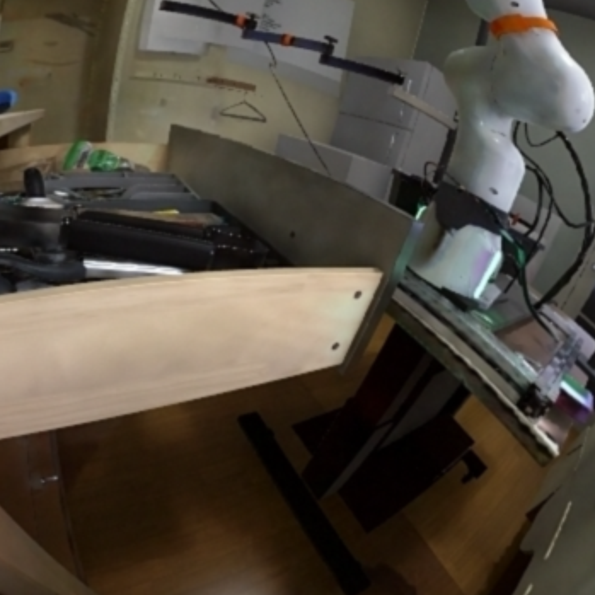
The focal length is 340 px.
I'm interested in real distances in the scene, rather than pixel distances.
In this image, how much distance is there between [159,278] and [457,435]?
1.16 m

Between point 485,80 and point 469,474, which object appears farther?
point 469,474

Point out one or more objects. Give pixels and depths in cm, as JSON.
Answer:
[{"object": "dark utensil", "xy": [67, 275], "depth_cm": 23.0}, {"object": "green bag", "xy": [91, 155], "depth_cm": 60.8}]

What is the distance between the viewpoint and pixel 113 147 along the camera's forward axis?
735mm

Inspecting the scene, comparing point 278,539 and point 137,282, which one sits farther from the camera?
point 278,539

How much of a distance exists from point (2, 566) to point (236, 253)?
36.4 centimetres

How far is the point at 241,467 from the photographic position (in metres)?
0.94

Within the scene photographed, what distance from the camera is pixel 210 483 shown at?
86.3 centimetres

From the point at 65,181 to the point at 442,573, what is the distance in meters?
1.48

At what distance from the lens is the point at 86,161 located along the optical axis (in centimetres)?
60.4

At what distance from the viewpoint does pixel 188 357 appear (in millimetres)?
240

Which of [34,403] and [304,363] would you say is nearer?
[34,403]

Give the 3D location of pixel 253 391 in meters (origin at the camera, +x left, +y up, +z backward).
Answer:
(0.168, -0.359, -1.250)

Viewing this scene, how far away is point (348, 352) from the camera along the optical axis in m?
0.37

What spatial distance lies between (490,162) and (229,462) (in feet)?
3.32

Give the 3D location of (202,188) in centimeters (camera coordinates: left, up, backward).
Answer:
(19.1, 23.1, -65.8)

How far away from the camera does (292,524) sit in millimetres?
820

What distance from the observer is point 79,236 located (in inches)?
9.54
